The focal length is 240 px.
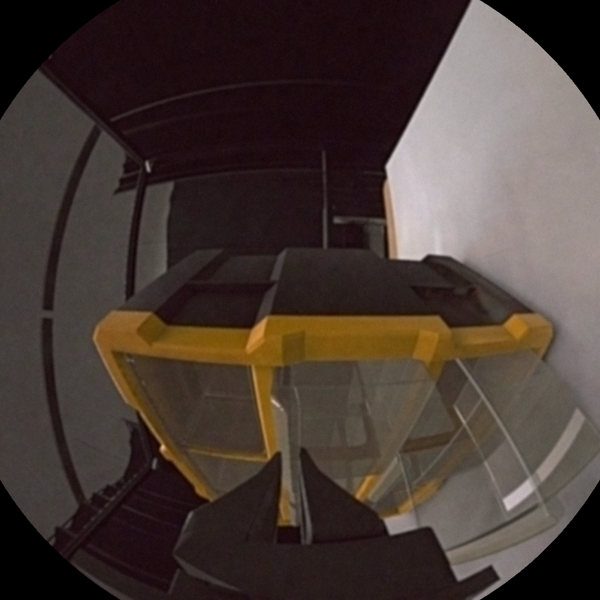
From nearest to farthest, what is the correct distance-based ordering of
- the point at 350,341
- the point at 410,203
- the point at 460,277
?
the point at 350,341 < the point at 460,277 < the point at 410,203

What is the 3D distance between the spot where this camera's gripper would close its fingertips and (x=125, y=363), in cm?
11.4

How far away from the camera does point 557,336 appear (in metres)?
0.102

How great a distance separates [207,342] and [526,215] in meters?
0.252

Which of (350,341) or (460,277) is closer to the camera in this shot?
(350,341)

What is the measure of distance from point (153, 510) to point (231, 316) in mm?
1773

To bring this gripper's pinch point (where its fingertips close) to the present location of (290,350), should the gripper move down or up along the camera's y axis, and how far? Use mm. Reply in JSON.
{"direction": "up", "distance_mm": 66}

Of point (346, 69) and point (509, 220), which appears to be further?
point (346, 69)

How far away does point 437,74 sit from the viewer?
189mm

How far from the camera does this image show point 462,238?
23.4 centimetres

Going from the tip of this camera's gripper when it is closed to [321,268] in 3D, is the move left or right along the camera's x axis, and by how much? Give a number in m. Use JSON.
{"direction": "right", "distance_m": 0.022}

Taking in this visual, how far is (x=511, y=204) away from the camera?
0.145 m

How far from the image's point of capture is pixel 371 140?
1.271 meters

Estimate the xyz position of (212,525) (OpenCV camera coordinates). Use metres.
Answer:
(-0.024, 0.061, 0.042)

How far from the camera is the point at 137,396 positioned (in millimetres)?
127

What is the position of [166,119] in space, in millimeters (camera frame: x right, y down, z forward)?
(-858, -1163, 1074)

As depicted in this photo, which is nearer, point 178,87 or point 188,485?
point 178,87

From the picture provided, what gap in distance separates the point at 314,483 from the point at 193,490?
187.5cm

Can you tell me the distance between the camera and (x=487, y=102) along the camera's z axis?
0.431ft

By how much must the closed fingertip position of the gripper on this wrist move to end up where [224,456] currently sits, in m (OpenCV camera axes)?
(-0.058, 0.044, 0.052)

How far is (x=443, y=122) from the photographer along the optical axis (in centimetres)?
21.9

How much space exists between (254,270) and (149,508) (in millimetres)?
1789

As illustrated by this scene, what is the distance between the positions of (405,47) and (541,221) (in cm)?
122.2

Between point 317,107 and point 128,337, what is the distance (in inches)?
61.74

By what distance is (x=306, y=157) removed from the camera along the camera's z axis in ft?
4.212

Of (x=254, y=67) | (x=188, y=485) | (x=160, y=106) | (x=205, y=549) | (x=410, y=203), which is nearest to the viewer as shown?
(x=205, y=549)

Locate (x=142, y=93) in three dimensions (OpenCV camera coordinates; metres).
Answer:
(-0.906, -1.185, 0.800)
